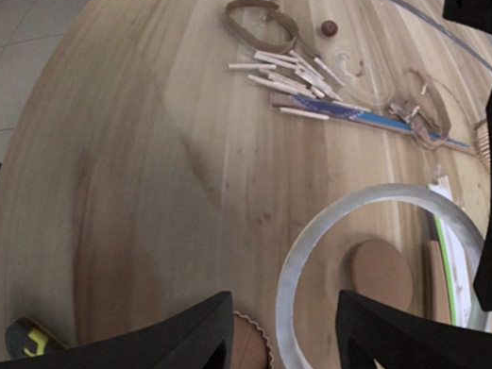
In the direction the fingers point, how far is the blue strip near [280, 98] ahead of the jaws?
approx. 186 mm
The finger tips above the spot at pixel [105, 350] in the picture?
yep
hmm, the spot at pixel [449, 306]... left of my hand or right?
right
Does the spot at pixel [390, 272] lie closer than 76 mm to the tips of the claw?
nope
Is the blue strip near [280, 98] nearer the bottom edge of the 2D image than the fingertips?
nope
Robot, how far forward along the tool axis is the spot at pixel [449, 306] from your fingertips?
approx. 118 mm
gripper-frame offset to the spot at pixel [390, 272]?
right: 99 mm, down: 64 mm, forward: 127 mm
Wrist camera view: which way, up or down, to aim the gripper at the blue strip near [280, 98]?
up
